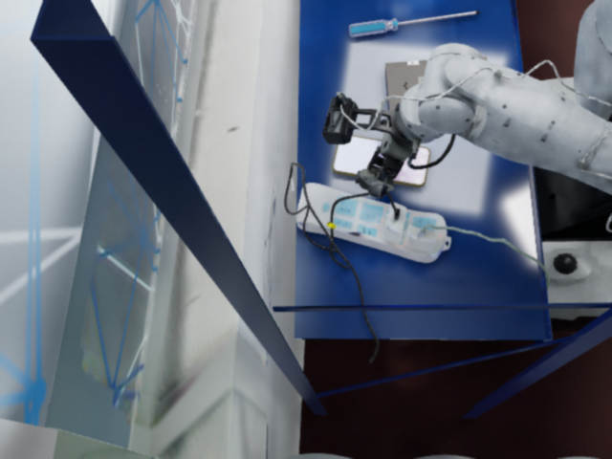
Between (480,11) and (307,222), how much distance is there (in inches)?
20.63

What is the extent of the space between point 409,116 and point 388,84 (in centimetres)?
24.8

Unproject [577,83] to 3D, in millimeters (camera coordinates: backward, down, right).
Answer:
(-1112, -248, 462)

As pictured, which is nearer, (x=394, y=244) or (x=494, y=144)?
(x=494, y=144)

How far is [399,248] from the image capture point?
1.021 metres

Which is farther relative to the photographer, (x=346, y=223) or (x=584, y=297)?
(x=584, y=297)

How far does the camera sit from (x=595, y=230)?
155.0 cm

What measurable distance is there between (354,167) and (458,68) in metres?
0.317

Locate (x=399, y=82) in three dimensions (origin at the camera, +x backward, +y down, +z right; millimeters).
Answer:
(-1140, -256, 163)

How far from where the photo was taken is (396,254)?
3.432 feet

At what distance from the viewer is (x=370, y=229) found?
1036 millimetres

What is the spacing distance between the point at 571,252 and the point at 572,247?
2.2 cm

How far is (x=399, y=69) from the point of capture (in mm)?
1150

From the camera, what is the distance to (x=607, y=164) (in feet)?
2.640

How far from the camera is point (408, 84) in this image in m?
1.137

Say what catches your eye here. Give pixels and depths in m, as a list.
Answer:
- white charger (417, 240): 0.977 m

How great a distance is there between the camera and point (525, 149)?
0.835m
